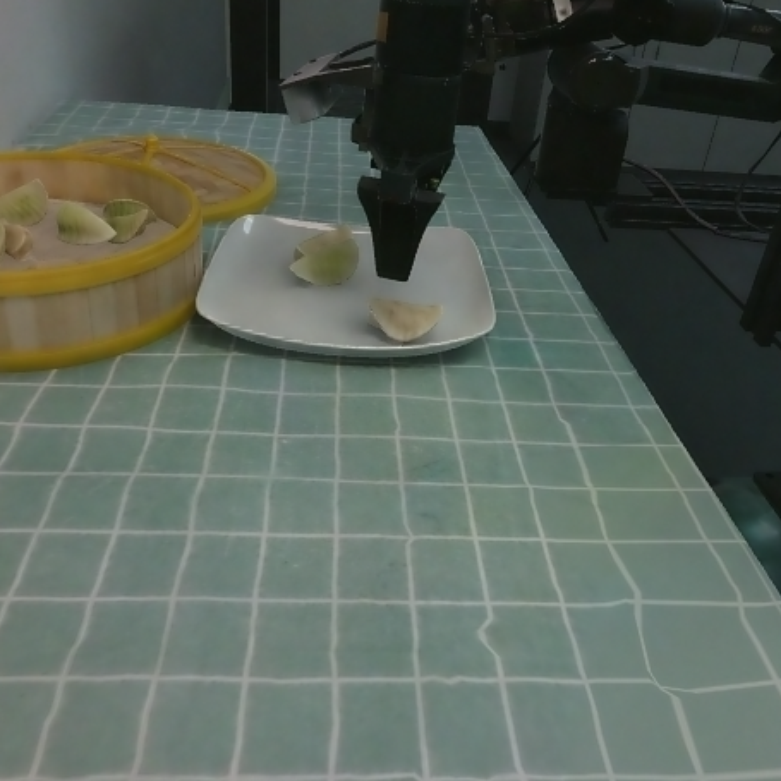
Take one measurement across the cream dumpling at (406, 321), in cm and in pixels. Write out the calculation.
Physical size ≈ 5.5 cm
Edge pixels: (367, 317), (435, 324)
Size in pixels = sqrt((435 - 367)^2 + (324 - 317)^2) = 68 px
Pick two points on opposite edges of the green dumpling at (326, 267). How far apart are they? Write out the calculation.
Physical size ≈ 5.4 cm
Edge pixels: (302, 278), (360, 253)
Size in pixels = sqrt((360 - 302)^2 + (278 - 253)^2) = 63 px
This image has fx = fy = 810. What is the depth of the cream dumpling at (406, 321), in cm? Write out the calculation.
Distance from the camera = focal length * physical size / size in pixels = 810 * 5.5 / 68 = 65.5 cm
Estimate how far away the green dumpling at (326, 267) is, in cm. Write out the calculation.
Distance from the camera = focal length * physical size / size in pixels = 810 * 5.4 / 63 = 69.4 cm
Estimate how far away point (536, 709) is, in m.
0.366
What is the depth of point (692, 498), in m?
0.506
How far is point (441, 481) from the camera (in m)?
0.497
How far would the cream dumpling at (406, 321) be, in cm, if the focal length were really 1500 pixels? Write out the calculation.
Distance from the camera = focal length * physical size / size in pixels = 1500 * 5.5 / 68 = 121.3 cm
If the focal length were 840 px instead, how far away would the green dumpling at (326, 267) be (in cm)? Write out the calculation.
Distance from the camera = focal length * physical size / size in pixels = 840 * 5.4 / 63 = 72.0 cm
